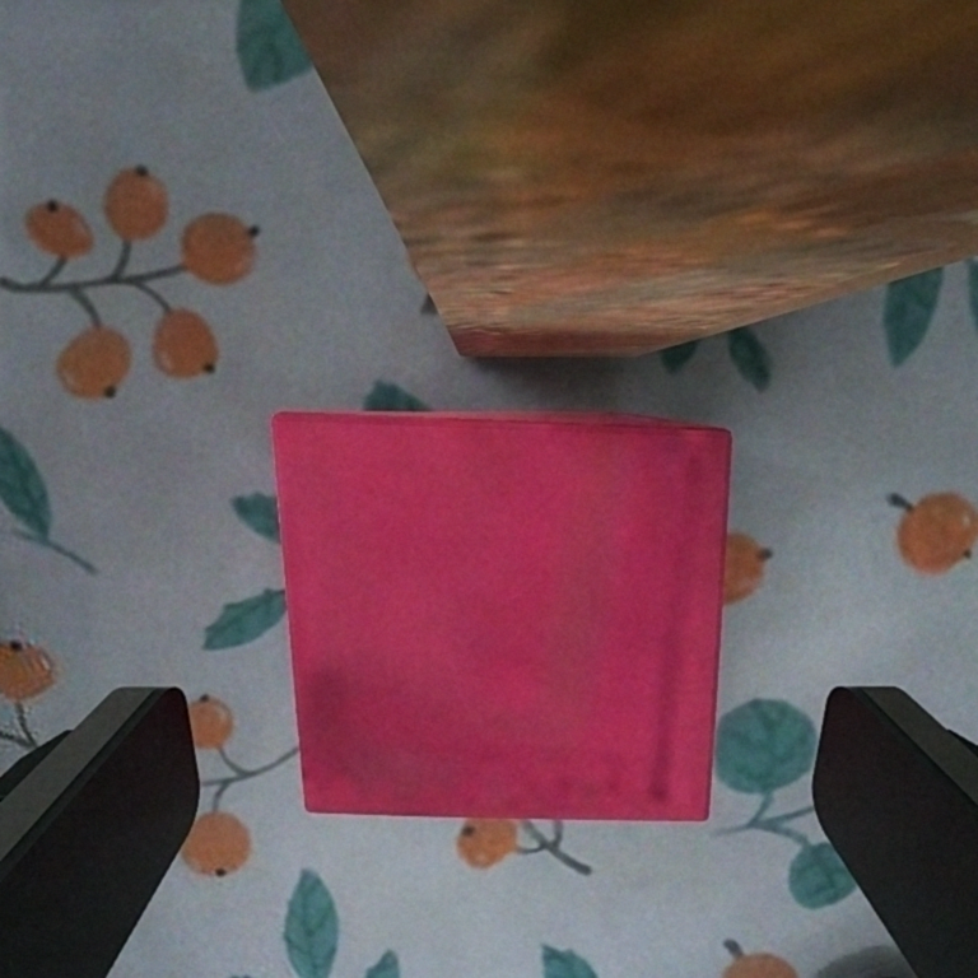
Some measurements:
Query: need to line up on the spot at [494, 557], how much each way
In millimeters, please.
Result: left: 1 millimetre, then up: 17 millimetres
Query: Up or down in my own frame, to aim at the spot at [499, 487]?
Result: up
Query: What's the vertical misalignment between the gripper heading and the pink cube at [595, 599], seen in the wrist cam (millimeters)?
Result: up: 10 millimetres
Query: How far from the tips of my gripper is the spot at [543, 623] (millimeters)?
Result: 19 millimetres
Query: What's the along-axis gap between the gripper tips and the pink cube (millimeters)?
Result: 18 millimetres
